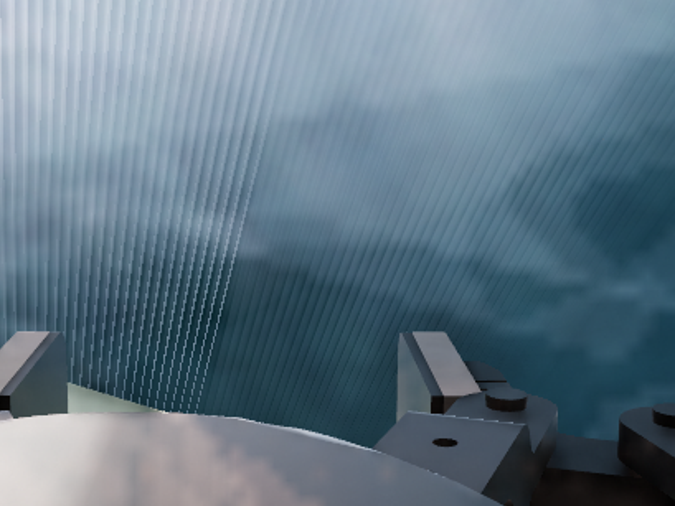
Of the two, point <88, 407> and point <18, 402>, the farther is point <88, 407>.
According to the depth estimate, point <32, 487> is 4.9 cm from the camera.
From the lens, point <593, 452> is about 14.6 cm away.
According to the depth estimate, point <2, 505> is 4.7 cm from the camera.
